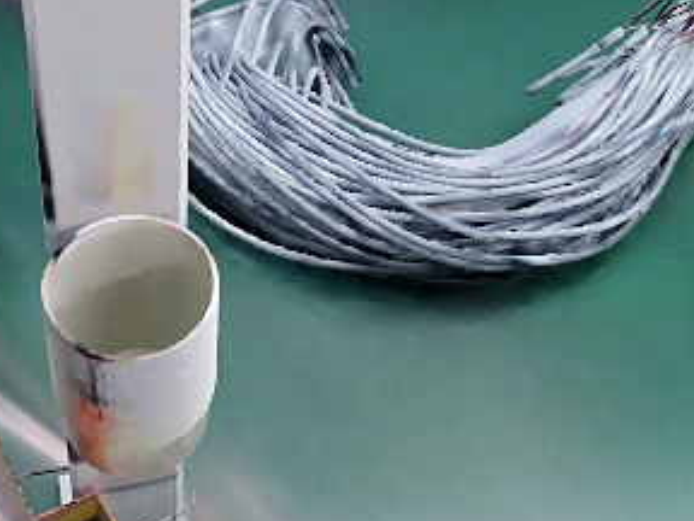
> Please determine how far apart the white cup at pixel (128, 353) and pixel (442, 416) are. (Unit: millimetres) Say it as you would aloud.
Three hundred fifty millimetres
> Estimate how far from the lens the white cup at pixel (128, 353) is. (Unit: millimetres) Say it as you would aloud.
Six hundred thirty-nine millimetres
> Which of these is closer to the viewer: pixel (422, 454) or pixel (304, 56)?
Pixel (422, 454)
